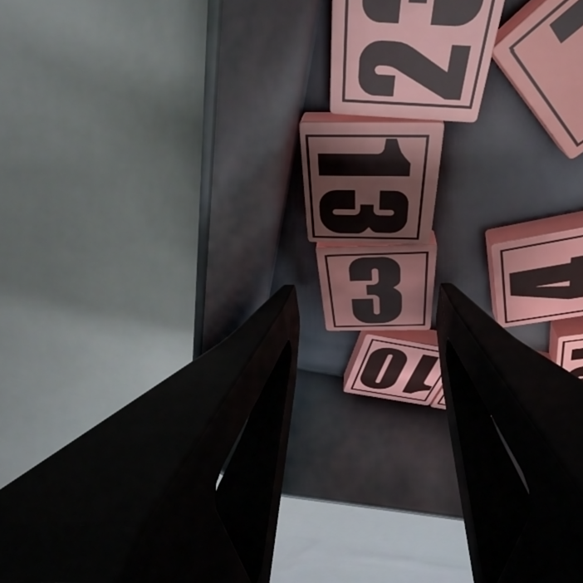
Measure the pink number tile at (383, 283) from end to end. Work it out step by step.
Physical size ≈ 3.0 cm
Edges: (321, 290), (434, 279)
Apparent size = √((434 − 321)² + (290 − 279)²) = 114 px
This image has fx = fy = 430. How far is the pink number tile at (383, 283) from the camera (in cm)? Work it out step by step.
Distance = focal length × physical size ÷ apparent size = 430 × 3.0 ÷ 114 = 11.3 cm
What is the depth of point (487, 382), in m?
0.07
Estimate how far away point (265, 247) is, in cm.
10.8
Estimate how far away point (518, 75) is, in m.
0.08
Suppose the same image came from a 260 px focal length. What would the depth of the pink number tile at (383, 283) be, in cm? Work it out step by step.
Distance = focal length × physical size ÷ apparent size = 260 × 3.0 ÷ 114 = 6.8 cm
